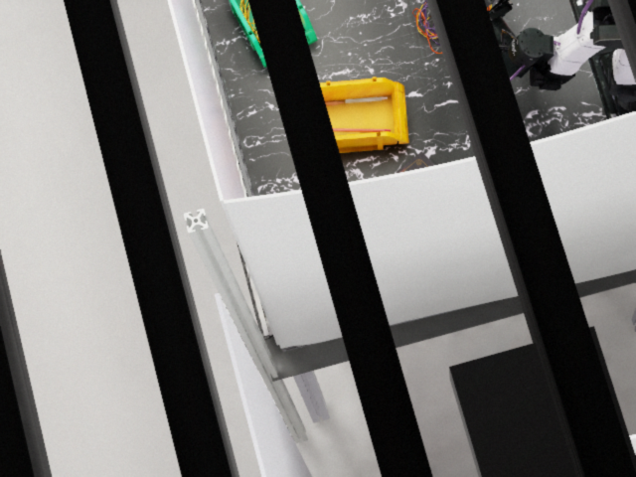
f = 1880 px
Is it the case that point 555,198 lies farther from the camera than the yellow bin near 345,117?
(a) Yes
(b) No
(b)
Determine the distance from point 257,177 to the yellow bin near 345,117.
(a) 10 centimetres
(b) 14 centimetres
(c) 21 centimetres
(c)
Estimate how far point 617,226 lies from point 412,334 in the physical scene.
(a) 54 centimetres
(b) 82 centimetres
(a)
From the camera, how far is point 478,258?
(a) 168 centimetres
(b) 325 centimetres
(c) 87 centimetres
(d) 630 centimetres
(b)
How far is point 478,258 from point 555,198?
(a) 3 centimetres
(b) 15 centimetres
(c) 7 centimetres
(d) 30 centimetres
(d)
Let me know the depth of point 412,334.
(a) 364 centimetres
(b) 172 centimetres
(a)
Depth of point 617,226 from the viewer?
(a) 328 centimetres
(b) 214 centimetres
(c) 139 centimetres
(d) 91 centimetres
(a)
